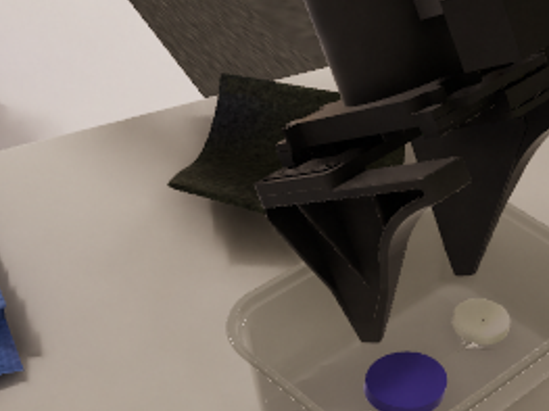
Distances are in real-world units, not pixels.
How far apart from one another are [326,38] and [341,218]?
0.072 metres

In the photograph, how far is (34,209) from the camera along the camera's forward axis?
653 millimetres

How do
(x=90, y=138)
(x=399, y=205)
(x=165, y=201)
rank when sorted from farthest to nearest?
(x=90, y=138) > (x=165, y=201) > (x=399, y=205)

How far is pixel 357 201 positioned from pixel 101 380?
172 mm

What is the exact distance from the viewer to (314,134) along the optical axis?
1.497 ft

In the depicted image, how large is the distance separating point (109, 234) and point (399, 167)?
256 mm

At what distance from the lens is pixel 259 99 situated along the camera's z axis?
72.1cm

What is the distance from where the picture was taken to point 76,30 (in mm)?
1130

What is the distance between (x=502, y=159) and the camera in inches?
19.05

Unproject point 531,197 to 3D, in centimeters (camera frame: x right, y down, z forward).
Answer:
(15.3, -0.5, 67.3)

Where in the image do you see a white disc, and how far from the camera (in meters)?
(485, 316), 0.575 meters

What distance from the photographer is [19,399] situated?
0.538 metres

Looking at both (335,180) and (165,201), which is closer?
(335,180)

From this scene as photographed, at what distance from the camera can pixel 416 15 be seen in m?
0.425

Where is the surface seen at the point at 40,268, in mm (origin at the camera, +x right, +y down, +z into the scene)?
(-121, 33, 613)

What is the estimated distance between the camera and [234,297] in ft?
1.958

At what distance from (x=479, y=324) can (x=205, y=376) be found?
0.454 feet
